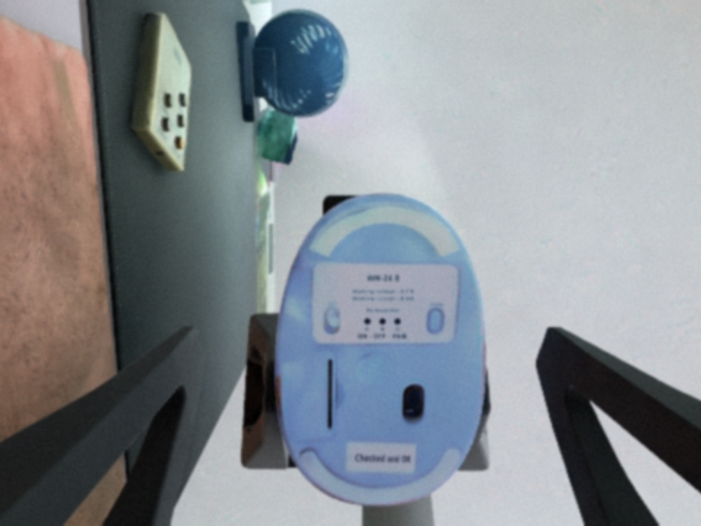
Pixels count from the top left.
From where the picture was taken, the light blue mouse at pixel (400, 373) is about 126 mm away.
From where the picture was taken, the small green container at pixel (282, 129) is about 607 mm away.
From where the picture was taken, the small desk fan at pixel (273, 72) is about 503 mm away.
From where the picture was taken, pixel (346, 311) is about 122 mm away.
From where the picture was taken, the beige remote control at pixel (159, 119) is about 245 mm away.
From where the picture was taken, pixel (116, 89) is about 221 mm away.
